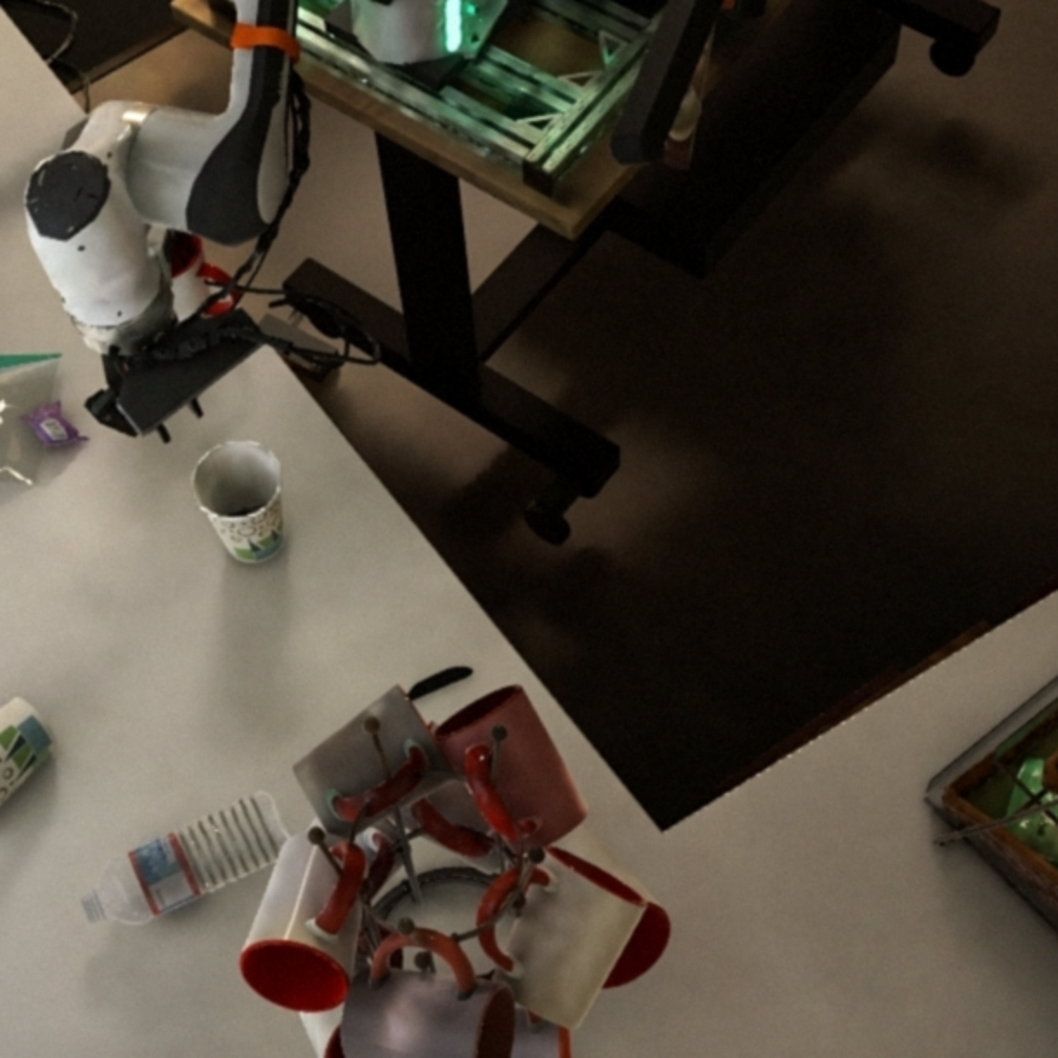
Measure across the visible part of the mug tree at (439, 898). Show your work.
Real size: about 28.2 cm
Endpoints: (273, 1004), (586, 805)
Size in pixels = sqrt((586 - 273)^2 + (1004 - 805)^2) = 371 px
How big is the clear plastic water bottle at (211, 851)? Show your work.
Real size: about 19.3 cm
Endpoints: (85, 910), (281, 819)
Size in pixels = sqrt((281 - 85)^2 + (910 - 819)^2) = 216 px
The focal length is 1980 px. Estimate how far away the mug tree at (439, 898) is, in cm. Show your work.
Distance from the camera = focal length * real size / size in pixels = 1980 * 28.2 / 371 = 150.5 cm
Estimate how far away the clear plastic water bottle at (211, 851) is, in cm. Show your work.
Distance from the camera = focal length * real size / size in pixels = 1980 * 19.3 / 216 = 176.9 cm
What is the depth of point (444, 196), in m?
2.481
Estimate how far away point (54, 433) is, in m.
2.058
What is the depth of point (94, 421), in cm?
207.8
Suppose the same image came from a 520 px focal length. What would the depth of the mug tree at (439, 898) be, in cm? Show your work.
Distance from the camera = focal length * real size / size in pixels = 520 * 28.2 / 371 = 39.5 cm
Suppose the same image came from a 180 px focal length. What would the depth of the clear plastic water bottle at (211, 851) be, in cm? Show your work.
Distance from the camera = focal length * real size / size in pixels = 180 * 19.3 / 216 = 16.1 cm
